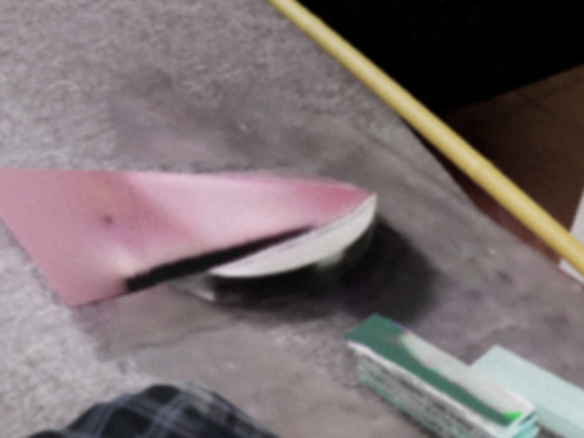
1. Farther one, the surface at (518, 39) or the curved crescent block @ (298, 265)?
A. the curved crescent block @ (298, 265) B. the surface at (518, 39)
B.
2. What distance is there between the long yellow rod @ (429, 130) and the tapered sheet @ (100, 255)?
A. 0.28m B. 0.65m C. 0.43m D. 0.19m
A.
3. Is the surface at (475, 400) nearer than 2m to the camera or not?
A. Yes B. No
A.
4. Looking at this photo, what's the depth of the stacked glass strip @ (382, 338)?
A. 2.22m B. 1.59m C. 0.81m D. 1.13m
B.
